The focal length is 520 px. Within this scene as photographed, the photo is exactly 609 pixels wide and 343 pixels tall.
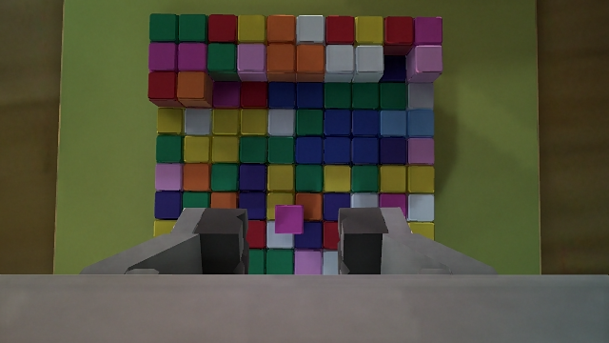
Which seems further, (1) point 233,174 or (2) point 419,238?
(1) point 233,174

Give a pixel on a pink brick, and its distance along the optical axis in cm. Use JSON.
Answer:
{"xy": [427, 62], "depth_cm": 14.1}

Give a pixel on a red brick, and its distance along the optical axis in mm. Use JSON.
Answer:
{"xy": [163, 94], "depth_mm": 140}

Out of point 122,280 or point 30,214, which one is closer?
point 122,280

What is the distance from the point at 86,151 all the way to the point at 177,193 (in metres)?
0.079

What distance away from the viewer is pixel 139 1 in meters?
0.211

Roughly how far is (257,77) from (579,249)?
0.150 metres

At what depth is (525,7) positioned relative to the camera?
0.694 feet

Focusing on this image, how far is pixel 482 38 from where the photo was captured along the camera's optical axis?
211 millimetres

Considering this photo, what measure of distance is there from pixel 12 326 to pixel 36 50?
181 mm

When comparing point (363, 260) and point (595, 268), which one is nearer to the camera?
point (363, 260)

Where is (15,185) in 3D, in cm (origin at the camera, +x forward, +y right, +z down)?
(21.0, -11.6, 0.6)

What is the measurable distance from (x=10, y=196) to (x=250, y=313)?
0.599ft

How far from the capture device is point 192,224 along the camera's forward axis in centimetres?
11.3

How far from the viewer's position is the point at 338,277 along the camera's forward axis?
75 millimetres

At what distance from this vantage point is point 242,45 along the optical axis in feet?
0.464

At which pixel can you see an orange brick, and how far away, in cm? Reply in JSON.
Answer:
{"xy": [187, 87], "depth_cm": 14.1}

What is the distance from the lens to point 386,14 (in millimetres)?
211

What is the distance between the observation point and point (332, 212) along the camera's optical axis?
0.487ft

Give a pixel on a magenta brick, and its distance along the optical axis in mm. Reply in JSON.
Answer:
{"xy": [285, 218], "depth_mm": 139}

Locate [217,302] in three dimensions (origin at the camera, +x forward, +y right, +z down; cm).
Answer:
(6.8, -1.1, 1.7)
